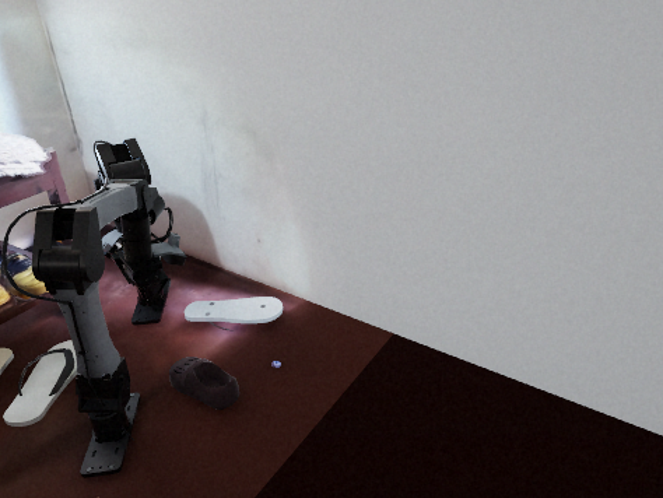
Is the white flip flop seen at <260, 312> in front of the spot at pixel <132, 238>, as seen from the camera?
no
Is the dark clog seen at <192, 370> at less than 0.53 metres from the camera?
no
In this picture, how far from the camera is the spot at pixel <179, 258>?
about 1.33 metres
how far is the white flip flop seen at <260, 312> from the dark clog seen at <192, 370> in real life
about 0.26 metres
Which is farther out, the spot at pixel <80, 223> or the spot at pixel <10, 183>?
the spot at pixel <10, 183>
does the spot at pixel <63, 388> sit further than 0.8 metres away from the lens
yes
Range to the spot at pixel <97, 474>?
about 1.09 metres
